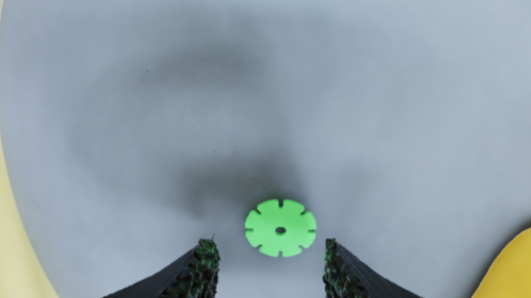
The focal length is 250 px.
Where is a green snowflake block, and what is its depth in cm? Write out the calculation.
Position in the image: (266, 223)
Edges: (247, 228), (315, 228)
Span in the image = 315 − 247 = 68 px
Actual span ≈ 3.1 cm
Depth = focal length × actual span / span in the image = 250 × 3.1 / 68 = 11.4 cm
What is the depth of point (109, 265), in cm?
13.3
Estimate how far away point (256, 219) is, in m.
0.109
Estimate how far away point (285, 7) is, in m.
0.084
